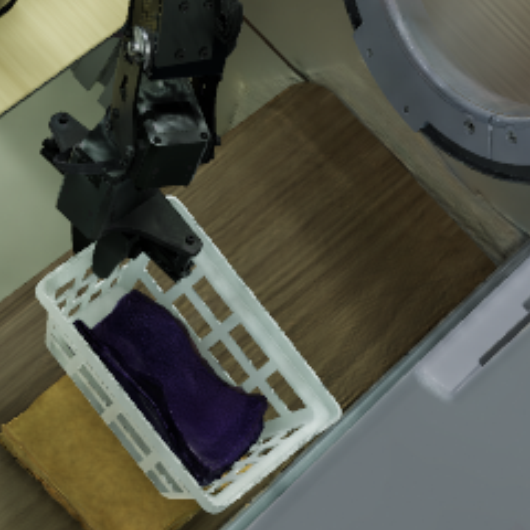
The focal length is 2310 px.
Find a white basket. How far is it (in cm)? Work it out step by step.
Pixel: (319, 418)
Endpoints: (101, 418), (256, 298)
Size in pixels = sqrt((256 - 101)**2 + (418 - 298)**2) = 196 px
Real size ~ 10.0 cm
Distance = focal length * real size / size in pixels = 2310 * 10.0 / 196 = 117.9 cm
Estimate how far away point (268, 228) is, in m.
1.33
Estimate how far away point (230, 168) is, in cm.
134.0
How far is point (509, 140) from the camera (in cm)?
122.0
